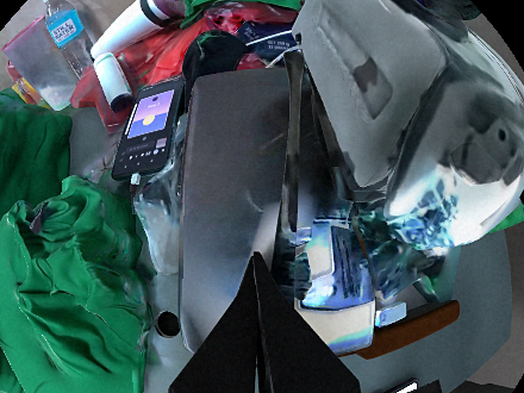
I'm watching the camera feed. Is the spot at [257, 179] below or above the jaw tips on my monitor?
In the camera image, the spot at [257, 179] is above the jaw tips.
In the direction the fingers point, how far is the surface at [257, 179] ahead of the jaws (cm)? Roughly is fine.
That'd be 5 cm.
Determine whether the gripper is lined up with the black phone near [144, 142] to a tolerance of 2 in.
no
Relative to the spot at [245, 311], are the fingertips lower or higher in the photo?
In the photo, the fingertips appear higher than the spot at [245, 311].
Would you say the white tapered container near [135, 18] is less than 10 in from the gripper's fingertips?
no
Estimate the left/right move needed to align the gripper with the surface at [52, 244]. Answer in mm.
175 mm to the left, more or less.
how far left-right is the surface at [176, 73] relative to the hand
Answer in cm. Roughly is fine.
It's 11 cm to the left.
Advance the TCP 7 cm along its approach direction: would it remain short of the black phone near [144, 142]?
yes
